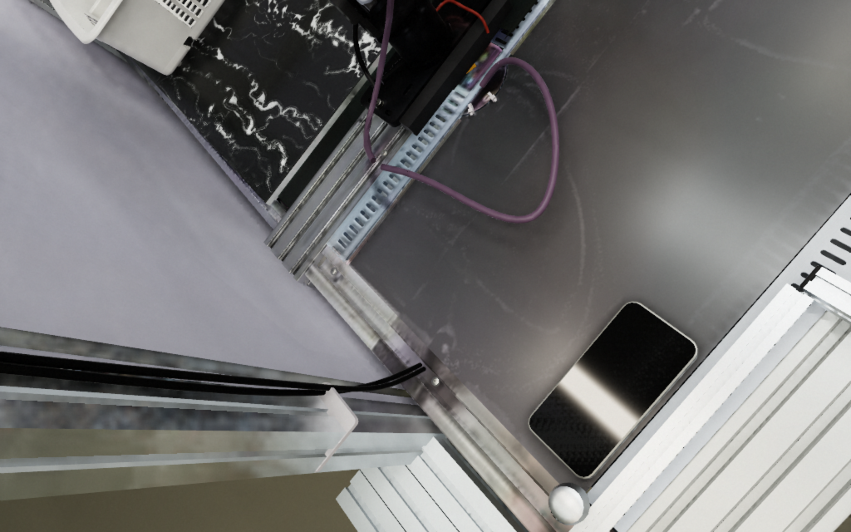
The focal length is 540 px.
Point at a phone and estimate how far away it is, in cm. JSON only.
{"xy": [622, 381], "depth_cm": 44.3}
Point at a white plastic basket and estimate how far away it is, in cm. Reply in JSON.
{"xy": [157, 48], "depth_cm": 85.9}
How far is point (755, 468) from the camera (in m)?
0.394
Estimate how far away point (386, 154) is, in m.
0.645
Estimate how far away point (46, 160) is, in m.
0.464
